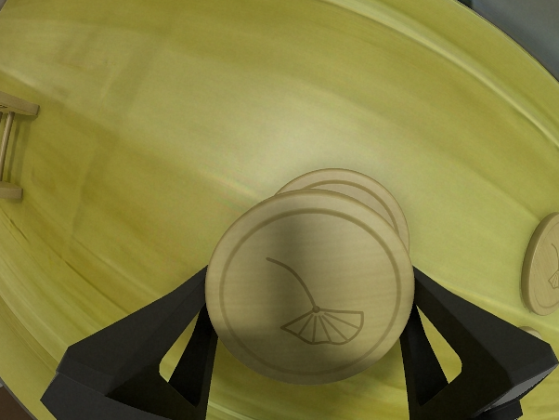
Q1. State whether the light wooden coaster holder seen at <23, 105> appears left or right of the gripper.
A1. Left.

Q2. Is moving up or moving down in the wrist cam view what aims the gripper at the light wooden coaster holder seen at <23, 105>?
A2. Up.

